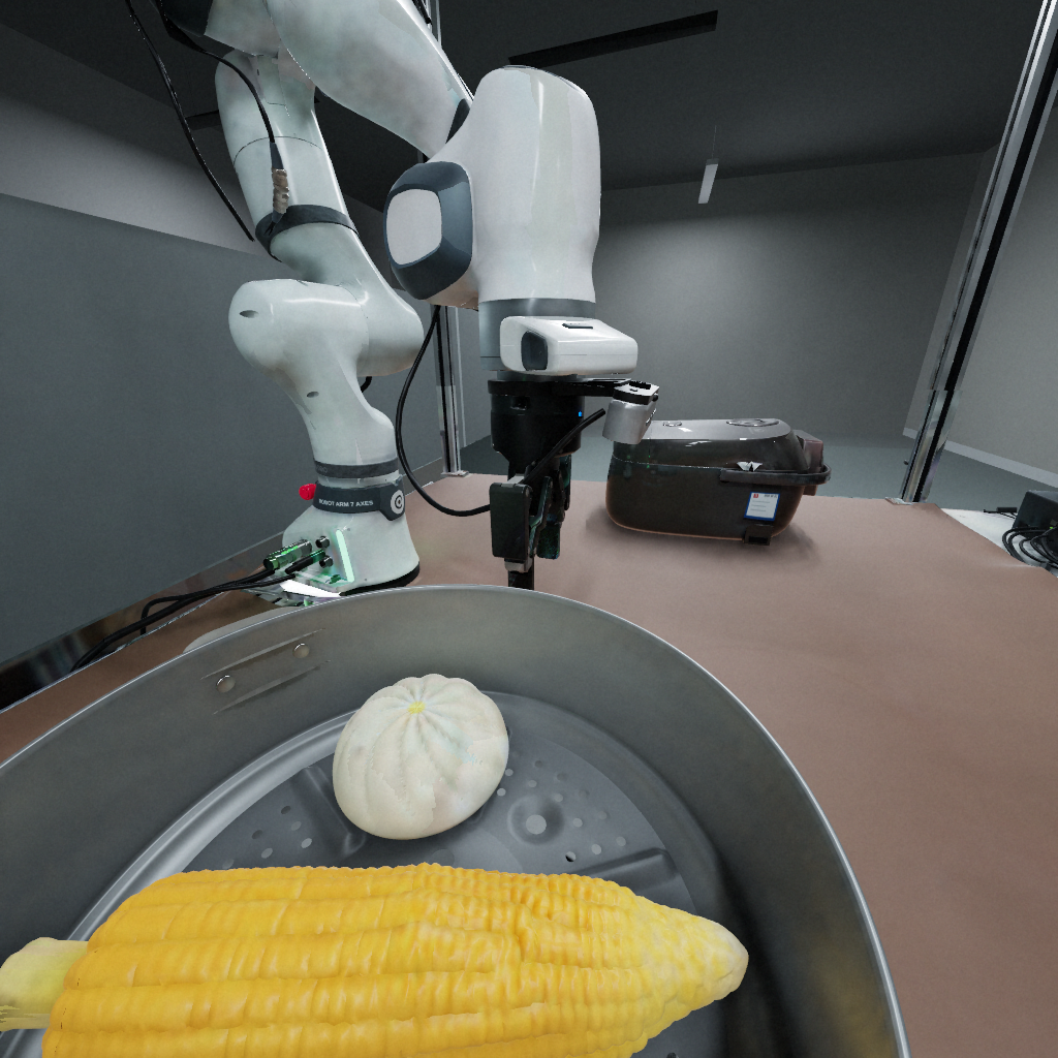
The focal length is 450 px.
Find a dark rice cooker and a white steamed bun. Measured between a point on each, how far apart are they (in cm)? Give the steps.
Dark rice cooker: pixel (745, 460), depth ≈ 73.9 cm
White steamed bun: pixel (432, 729), depth ≈ 19.5 cm
Offset across the image ≈ 44.9 cm
Depth offset = 73.9 − 19.5 = 54.4 cm
Straight-line distance = √(offset across the image² + depth offset²) = √(44.9² + 54.4²) = 70.5 cm
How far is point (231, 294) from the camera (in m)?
1.209
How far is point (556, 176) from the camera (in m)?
0.272
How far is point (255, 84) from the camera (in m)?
0.483
